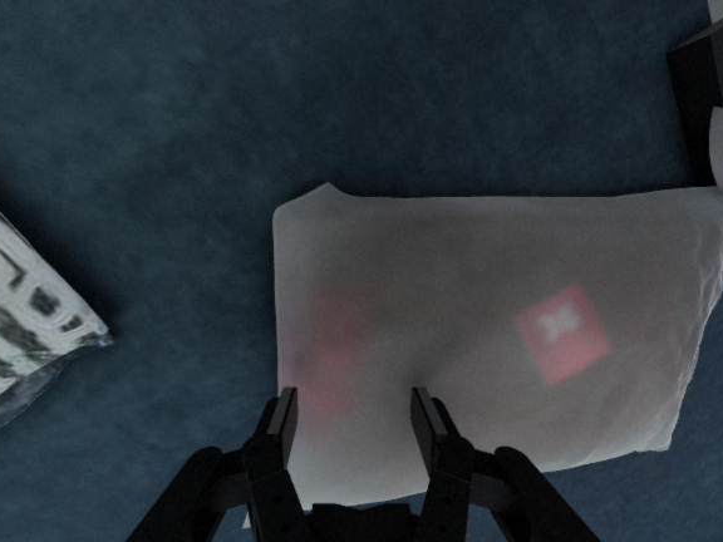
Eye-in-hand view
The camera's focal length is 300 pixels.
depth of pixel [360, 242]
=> The depth is 16.6 centimetres.
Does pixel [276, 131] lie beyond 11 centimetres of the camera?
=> Yes
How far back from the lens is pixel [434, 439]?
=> Close to 12.7 centimetres.
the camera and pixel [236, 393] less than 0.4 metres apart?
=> Yes
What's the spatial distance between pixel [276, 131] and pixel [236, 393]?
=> My estimate is 17.8 centimetres.
